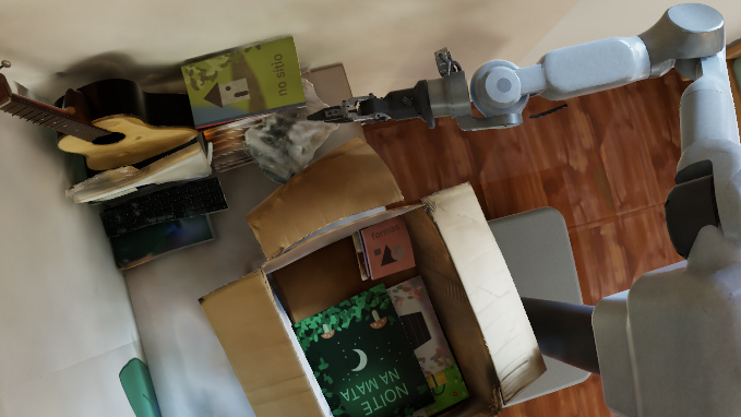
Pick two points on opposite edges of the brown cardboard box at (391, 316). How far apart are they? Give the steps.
Real size ≈ 55.5 cm
Endpoints: (243, 391), (505, 260)
Apparent size = √((505 - 243)² + (391 - 260)²) = 293 px
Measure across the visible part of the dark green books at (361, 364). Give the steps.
Real size ≈ 20.7 cm
Endpoints: (318, 384), (410, 342)
Apparent size = √((410 - 318)² + (384 - 342)²) = 101 px
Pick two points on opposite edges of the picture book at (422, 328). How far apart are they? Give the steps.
Real size ≈ 20.0 cm
Endpoints: (403, 282), (440, 371)
Apparent size = √((440 - 403)² + (371 - 282)²) = 96 px
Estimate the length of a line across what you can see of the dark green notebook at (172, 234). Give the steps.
Real size ≈ 21.8 cm
Endpoints: (113, 255), (211, 222)
Apparent size = √((211 - 113)² + (255 - 222)²) = 103 px
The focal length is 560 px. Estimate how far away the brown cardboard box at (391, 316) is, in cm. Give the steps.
Depth = focal length · real size / apparent size = 560 · 55.5 / 293 = 106.1 cm
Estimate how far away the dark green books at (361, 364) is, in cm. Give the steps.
Depth = focal length · real size / apparent size = 560 · 20.7 / 101 = 114.8 cm
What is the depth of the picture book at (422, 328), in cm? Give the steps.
Depth = focal length · real size / apparent size = 560 · 20.0 / 96 = 116.7 cm
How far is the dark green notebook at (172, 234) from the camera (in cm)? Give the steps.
Depth = focal length · real size / apparent size = 560 · 21.8 / 103 = 118.5 cm
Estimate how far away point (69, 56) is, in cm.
80.1
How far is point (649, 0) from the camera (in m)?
1.029
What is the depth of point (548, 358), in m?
1.597
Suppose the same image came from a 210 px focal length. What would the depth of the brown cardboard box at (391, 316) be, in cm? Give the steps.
Depth = focal length · real size / apparent size = 210 · 55.5 / 293 = 39.8 cm
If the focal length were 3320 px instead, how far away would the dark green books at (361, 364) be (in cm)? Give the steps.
Depth = focal length · real size / apparent size = 3320 · 20.7 / 101 = 680.4 cm
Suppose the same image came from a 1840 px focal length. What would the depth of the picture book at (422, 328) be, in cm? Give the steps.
Depth = focal length · real size / apparent size = 1840 · 20.0 / 96 = 383.3 cm
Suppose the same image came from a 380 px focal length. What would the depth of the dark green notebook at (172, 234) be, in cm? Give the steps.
Depth = focal length · real size / apparent size = 380 · 21.8 / 103 = 80.4 cm
